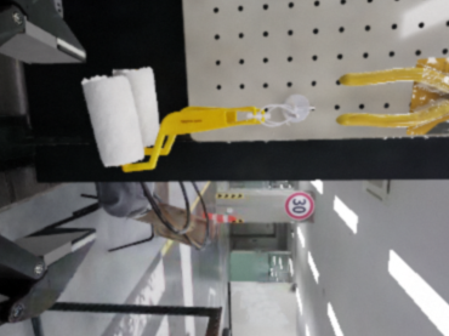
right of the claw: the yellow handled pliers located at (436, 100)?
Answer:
Yep.
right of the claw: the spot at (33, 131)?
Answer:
Nope.
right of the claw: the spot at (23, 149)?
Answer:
Nope.
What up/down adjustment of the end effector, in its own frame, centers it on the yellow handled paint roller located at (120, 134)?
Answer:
0.5 inches up.
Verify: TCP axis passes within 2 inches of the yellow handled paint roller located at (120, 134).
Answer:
Yep.
